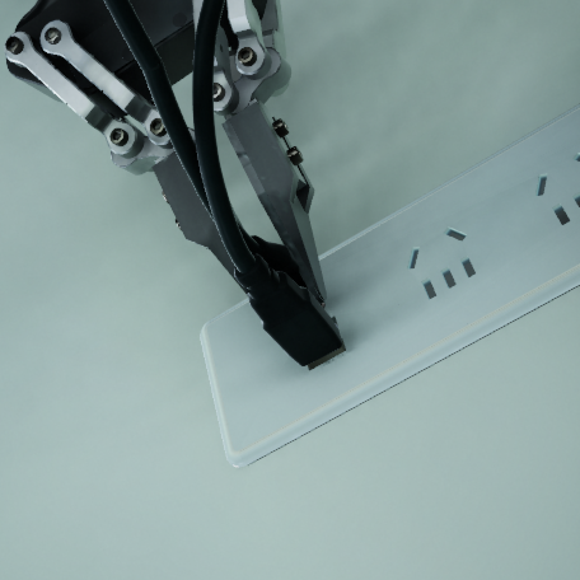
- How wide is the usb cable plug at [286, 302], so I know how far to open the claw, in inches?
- 0.7 inches
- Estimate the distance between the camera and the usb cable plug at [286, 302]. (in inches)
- 13.1 inches
